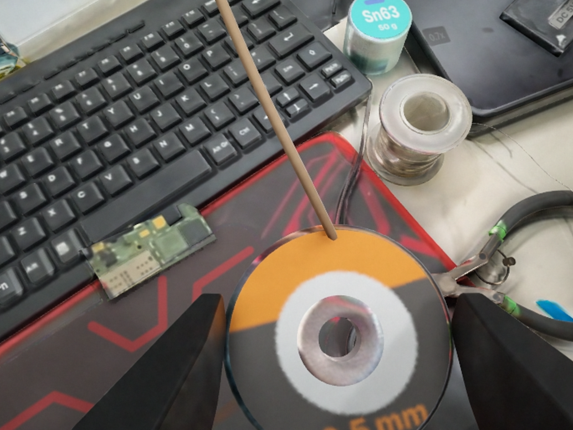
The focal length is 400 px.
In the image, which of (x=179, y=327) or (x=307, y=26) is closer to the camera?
(x=179, y=327)

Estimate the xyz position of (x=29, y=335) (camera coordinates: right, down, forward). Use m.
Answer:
(-0.135, 0.063, 0.212)

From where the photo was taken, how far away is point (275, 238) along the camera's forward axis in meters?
0.227

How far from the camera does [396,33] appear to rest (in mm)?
239

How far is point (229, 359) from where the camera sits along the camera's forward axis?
0.268ft

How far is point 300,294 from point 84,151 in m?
0.211

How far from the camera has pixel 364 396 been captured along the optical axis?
7.9 cm

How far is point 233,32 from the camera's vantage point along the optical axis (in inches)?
2.96

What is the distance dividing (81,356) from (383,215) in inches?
7.07

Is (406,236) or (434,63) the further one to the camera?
(434,63)

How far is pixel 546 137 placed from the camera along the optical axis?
0.822 ft

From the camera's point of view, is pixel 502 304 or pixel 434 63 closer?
pixel 502 304

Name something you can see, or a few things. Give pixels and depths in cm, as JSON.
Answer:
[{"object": "black green pliers", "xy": [570, 328], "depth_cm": 20.0}, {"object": "small green circuit board", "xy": [162, 250], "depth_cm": 22.2}, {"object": "small cylindrical container", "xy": [384, 18], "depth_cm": 24.3}, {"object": "solder wire spool", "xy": [423, 111], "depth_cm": 22.8}, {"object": "desoldering wick roll", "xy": [301, 399], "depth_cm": 7.9}]

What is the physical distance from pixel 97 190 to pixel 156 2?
145 mm

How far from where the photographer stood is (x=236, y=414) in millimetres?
198

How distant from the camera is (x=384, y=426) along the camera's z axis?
0.258 ft

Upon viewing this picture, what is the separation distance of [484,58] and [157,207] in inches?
8.67

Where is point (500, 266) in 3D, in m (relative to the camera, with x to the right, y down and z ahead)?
(0.123, 0.030, 0.225)
